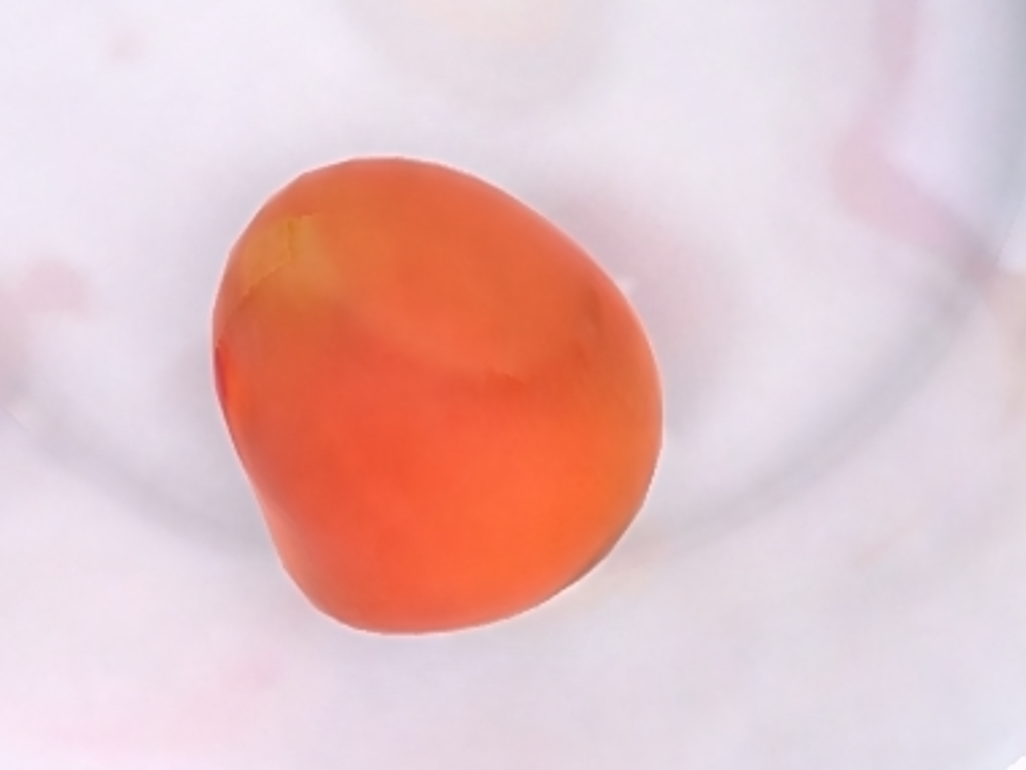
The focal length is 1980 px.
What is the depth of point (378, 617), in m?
0.232
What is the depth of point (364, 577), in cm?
22.6
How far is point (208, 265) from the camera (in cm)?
26.8
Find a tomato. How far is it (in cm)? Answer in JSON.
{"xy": [381, 367], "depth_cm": 21.2}
